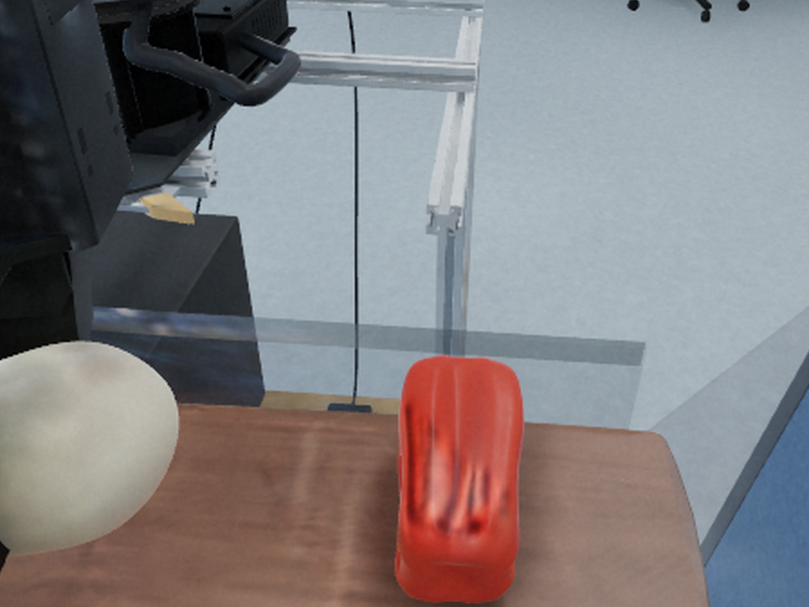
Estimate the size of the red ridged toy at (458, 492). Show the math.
Real span ≈ 6.9 cm
Edge pixels: (456, 601), (462, 356)
Apparent span = √((462 - 456)² + (601 - 356)²) = 245 px
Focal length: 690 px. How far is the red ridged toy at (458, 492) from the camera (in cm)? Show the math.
Distance = focal length · real span / apparent span = 690 · 6.9 / 245 = 19.4 cm
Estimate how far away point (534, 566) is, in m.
0.206
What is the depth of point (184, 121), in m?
0.377
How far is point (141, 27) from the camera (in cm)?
33.5
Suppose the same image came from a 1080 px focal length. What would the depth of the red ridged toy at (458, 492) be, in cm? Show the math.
Distance = focal length · real span / apparent span = 1080 · 6.9 / 245 = 30.4 cm
